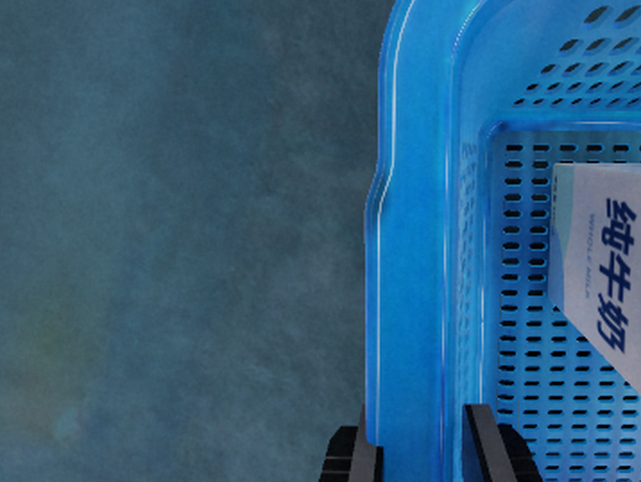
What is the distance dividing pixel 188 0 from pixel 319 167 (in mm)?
92

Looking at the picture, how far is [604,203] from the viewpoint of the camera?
0.116 metres

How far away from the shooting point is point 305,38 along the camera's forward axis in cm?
17.6

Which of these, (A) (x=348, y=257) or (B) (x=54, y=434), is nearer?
(A) (x=348, y=257)

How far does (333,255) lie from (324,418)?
0.085 meters

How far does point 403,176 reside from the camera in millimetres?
80

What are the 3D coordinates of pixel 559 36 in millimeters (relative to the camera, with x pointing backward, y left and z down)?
(-90, -63, -54)

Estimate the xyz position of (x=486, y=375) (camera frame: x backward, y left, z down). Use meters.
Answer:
(-0.191, -0.082, 0.064)

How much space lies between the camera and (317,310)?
20.6 centimetres

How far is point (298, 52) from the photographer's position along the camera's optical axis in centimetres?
17.8

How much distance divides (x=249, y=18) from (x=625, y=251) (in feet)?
0.573

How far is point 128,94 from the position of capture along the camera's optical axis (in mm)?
199

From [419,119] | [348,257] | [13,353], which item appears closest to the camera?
[419,119]

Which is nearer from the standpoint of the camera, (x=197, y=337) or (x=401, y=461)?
(x=401, y=461)

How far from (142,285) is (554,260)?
194mm

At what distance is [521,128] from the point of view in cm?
16.0

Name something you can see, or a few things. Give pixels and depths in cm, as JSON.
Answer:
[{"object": "blue basket", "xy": [439, 76], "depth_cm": 7.4}]

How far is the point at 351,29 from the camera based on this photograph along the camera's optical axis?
17.1 cm
